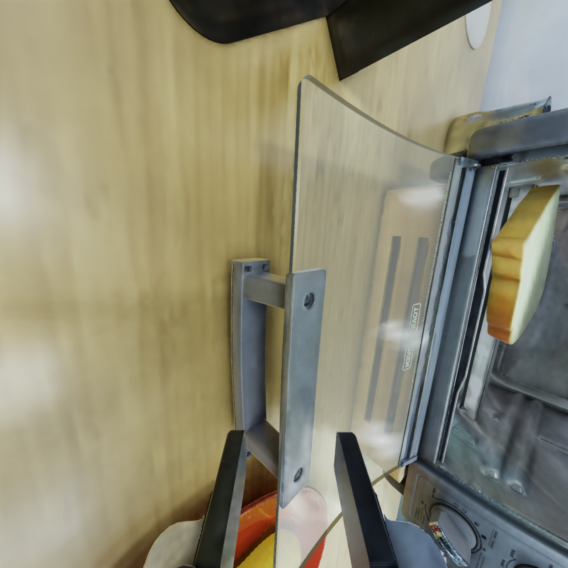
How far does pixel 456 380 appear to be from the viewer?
22.4 centimetres

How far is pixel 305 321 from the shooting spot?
0.361 feet

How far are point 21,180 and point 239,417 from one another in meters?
0.155

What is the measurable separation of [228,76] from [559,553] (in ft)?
1.293

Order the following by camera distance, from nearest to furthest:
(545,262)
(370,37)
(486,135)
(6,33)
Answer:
(6,33) → (370,37) → (486,135) → (545,262)

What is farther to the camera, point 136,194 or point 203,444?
point 203,444

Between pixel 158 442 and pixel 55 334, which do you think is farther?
pixel 158 442

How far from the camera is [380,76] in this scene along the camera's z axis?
0.660 feet

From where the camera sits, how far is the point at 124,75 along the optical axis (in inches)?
3.86

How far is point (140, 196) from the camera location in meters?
0.110

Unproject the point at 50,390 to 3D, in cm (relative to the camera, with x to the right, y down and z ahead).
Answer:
(-10.2, 4.7, 10.3)

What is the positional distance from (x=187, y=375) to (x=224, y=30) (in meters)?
0.186

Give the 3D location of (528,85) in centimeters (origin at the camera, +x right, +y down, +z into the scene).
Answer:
(36.9, -29.9, 35.5)

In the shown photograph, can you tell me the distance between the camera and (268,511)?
0.194 m

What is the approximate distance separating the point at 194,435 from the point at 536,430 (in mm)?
380

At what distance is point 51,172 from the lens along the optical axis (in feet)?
0.297

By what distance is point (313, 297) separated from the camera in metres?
0.112
